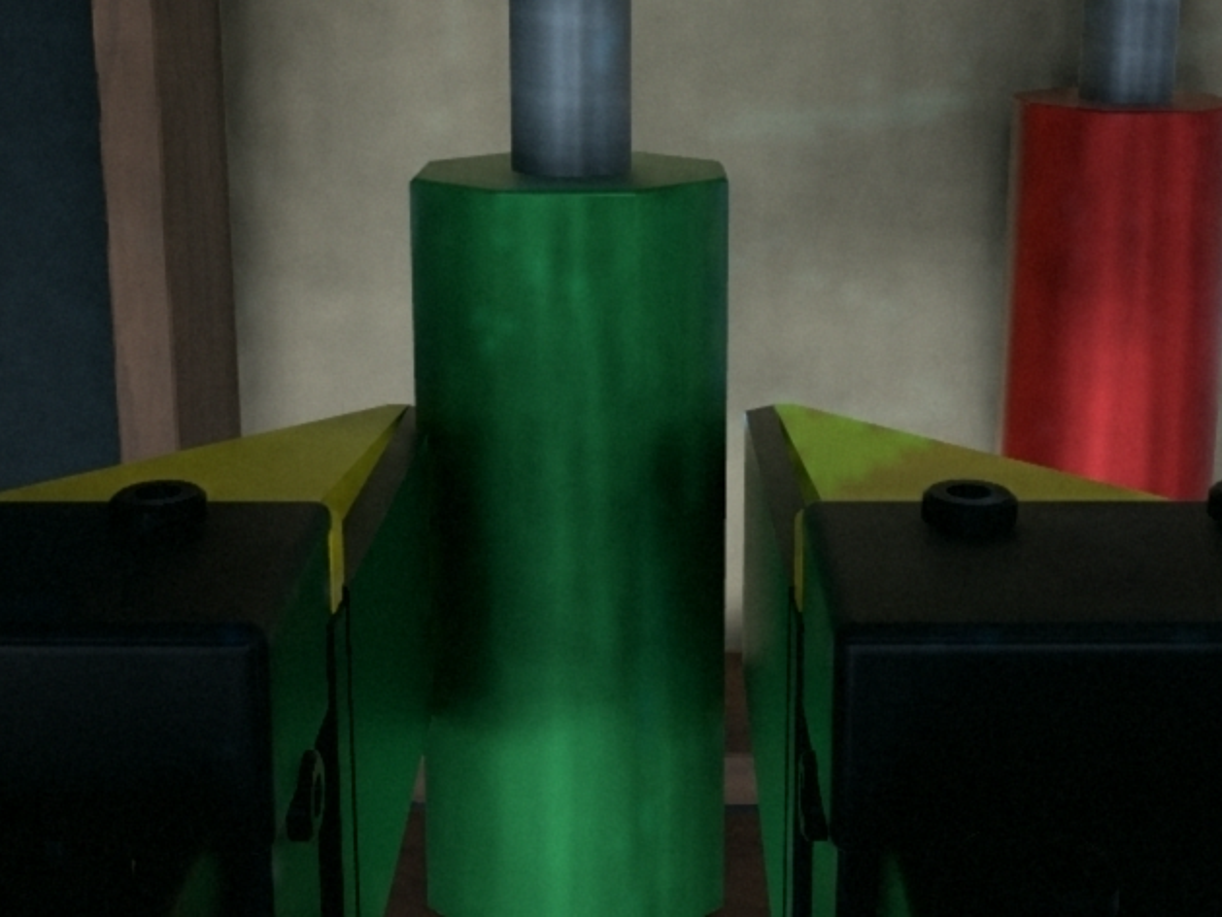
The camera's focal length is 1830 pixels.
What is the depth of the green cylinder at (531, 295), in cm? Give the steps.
Real span ≈ 1.8 cm
Opposite edges: (411, 295), (728, 295)
Span in the image = 728 - 411 = 317 px
Distance from the camera = focal length * real span / span in the image = 1830 * 1.8 / 317 = 10.4 cm
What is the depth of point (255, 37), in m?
0.167
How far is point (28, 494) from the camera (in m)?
0.080
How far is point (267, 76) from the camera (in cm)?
16.7
